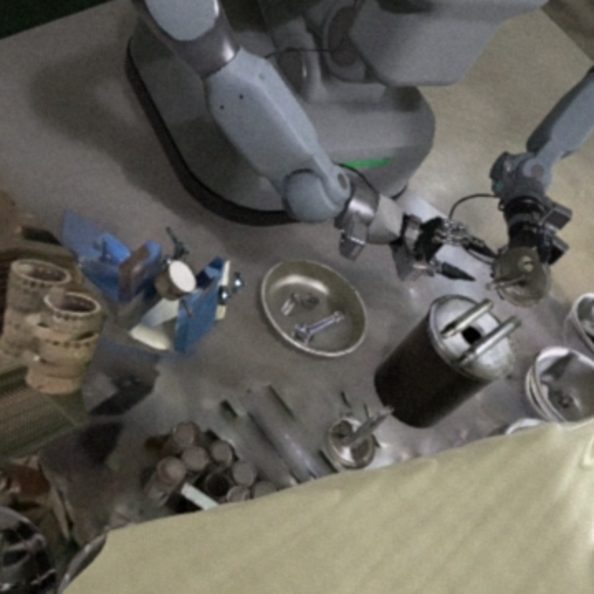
[request] Which is farther away in this picture, the surface at (432, 134) or the blue stand @ (201, 295)?
[reply] the surface at (432, 134)
[request] Which is farther away in this picture, the surface at (330, 75) or the surface at (435, 43)?
[reply] the surface at (330, 75)
[request] Which is farther away in this picture, the surface at (536, 153) or the surface at (386, 411)?
[reply] the surface at (536, 153)
[request] Checking: how far is the surface at (81, 558) from my camera right now?
[reply] 0.868 meters
[request] What is the distance between the camera and the surface at (220, 485)?
[reply] 0.983 meters
[request] How far is the surface at (432, 134) to the blue stand @ (201, 295)?
[reply] 0.667 meters
[request] What's the as-the-crow-flies distance from the surface at (81, 558) to the surface at (386, 411)?
[reply] 0.514 meters
